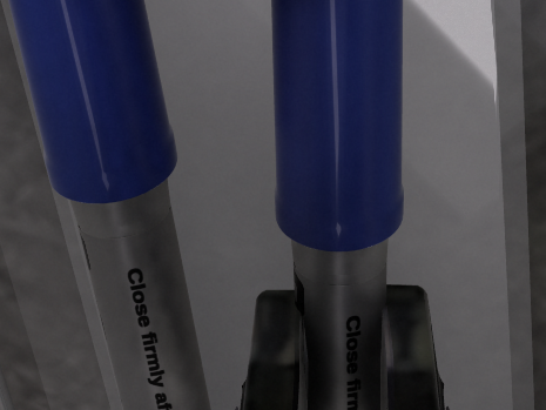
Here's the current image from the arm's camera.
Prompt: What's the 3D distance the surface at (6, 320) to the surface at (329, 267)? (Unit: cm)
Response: 7.0 cm

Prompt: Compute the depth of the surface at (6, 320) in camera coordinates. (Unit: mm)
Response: 211 mm

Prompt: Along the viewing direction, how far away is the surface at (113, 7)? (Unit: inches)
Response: 5.9 in

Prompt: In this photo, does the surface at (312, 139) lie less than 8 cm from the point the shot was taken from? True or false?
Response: false

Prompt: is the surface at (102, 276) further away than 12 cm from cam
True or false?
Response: true

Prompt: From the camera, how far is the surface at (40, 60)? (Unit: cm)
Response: 15.2 cm

